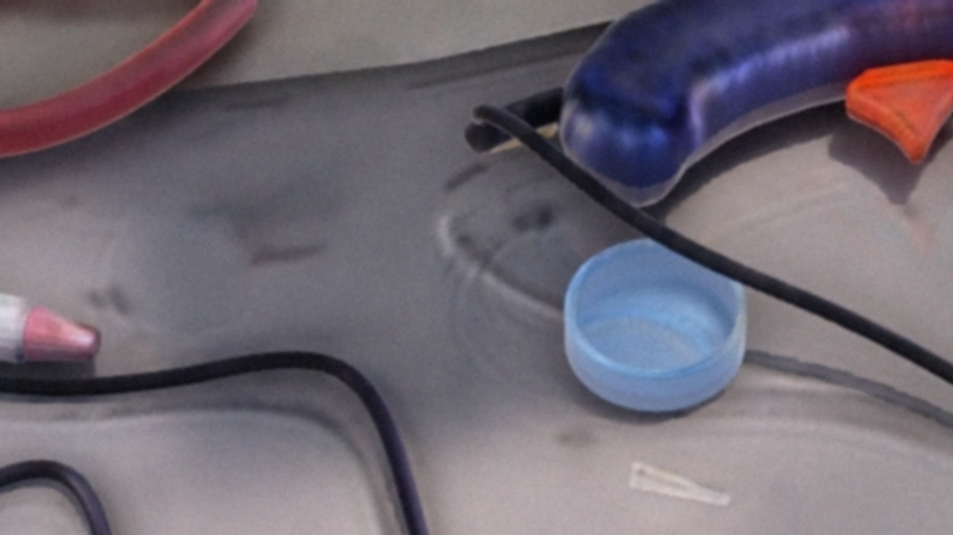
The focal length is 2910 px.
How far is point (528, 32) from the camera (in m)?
0.569
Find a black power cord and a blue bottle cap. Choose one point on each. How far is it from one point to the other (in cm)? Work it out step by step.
Black power cord: at (244, 367), depth ≈ 52.0 cm
Blue bottle cap: at (688, 326), depth ≈ 52.4 cm
Offset across the image ≈ 8.0 cm
Depth offset = 52.4 − 52.0 = 0.4 cm
Straight-line distance = √(offset across the image² + depth offset²) = √(8.0² + 0.4²) = 8.0 cm
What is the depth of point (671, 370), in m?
0.506
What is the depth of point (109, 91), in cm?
54.9
